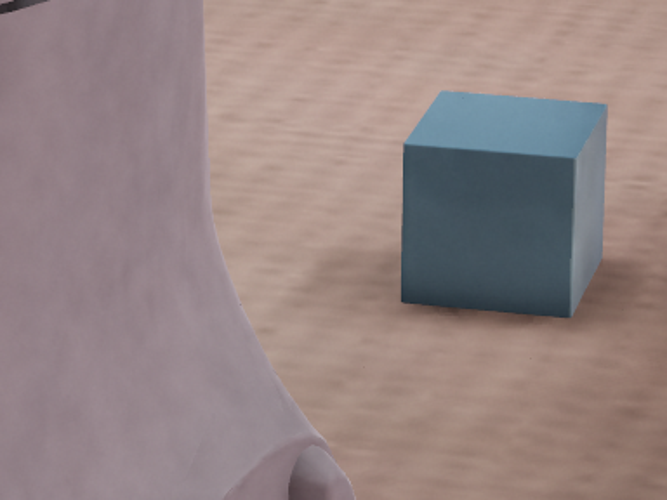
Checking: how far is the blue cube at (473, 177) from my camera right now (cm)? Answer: The depth is 68.0 cm.
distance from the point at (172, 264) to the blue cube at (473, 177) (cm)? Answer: About 31.9 cm.
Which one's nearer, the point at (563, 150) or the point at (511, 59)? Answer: It looks like the point at (563, 150) is nearer.
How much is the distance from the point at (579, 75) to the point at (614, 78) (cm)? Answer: Around 0.9 cm, point to point.
